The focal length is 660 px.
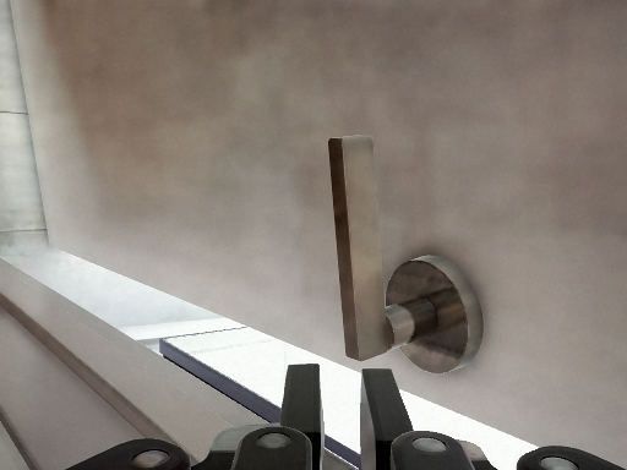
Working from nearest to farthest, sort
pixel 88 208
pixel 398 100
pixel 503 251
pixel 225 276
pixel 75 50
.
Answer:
pixel 503 251
pixel 398 100
pixel 225 276
pixel 75 50
pixel 88 208

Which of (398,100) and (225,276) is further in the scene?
(225,276)

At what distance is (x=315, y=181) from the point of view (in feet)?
1.526

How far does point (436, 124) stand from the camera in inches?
14.23

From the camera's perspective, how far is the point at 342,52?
16.37 inches

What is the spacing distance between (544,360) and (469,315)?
44 millimetres

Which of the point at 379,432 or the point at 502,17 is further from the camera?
the point at 502,17

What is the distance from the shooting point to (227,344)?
3.072 feet

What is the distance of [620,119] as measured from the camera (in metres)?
0.276

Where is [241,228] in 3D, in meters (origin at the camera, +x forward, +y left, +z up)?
(0.566, 0.062, 0.006)

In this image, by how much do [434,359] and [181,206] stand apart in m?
0.360

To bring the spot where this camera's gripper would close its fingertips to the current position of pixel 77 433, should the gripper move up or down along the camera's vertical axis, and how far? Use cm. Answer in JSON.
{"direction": "down", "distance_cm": 6.8}

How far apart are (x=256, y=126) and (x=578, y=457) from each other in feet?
1.448

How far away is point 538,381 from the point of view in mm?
336

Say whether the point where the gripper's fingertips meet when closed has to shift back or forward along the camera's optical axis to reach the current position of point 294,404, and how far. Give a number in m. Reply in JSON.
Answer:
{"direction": "back", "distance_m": 0.025}

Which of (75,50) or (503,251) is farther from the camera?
(75,50)

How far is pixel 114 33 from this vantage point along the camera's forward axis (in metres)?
0.725

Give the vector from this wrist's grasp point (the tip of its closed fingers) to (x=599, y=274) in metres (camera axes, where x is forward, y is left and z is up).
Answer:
(0.148, -0.124, 0.022)

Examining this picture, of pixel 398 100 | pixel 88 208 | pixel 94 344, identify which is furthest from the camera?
pixel 88 208

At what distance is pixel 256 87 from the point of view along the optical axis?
1.661 feet

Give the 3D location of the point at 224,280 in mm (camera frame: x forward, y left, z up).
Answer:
(611, 83, -43)

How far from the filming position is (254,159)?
52.9 cm

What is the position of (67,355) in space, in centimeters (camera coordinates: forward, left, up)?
(47.8, 17.9, -8.8)

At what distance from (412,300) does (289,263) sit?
0.159 metres

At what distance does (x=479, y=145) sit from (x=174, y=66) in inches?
14.53

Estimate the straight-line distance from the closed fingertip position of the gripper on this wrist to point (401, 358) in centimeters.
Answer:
28.1

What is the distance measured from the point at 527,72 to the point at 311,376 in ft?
0.737
